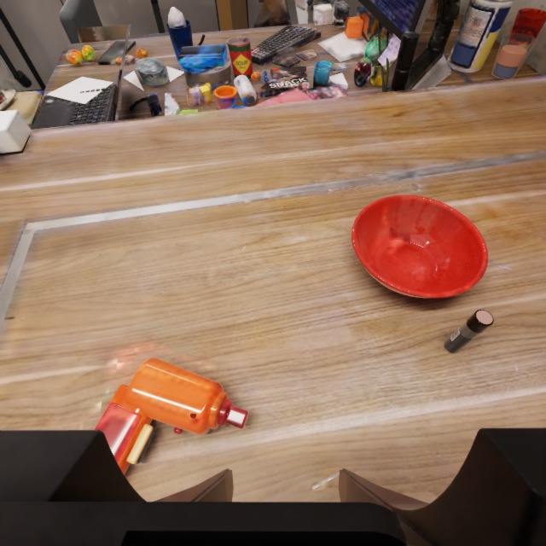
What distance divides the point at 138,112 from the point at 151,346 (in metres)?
0.770

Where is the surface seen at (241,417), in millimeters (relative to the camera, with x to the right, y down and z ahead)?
(-31, 140, 318)

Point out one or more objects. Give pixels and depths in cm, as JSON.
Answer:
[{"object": "keyboard", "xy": [280, 44], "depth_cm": 106.7}, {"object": "orange electric screwdriver", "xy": [149, 394], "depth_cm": 31.6}, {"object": "laptop", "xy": [54, 116], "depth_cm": 86.9}, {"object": "clear cup", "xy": [514, 51], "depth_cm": 90.4}, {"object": "lipstick", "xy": [478, 323], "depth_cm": 32.2}, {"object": "red bowl", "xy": [425, 256], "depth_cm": 45.7}]

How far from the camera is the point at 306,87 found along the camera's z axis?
0.945 m

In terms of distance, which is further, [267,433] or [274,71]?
[274,71]

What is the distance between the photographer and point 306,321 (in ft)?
1.338

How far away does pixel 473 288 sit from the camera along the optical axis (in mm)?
430

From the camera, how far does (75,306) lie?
0.426 m

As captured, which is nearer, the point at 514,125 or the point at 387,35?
the point at 514,125

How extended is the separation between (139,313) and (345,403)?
0.891 ft

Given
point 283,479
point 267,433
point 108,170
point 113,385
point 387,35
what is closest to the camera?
point 283,479

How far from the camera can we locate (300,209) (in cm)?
51.7

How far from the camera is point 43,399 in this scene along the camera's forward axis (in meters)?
0.361

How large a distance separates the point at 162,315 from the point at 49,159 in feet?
1.375

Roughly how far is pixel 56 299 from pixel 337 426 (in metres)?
0.383

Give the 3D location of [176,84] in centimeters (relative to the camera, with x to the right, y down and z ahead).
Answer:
(-29.1, -56.9, 98.8)

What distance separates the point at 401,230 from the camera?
470 mm

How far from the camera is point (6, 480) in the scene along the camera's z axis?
4.0 centimetres
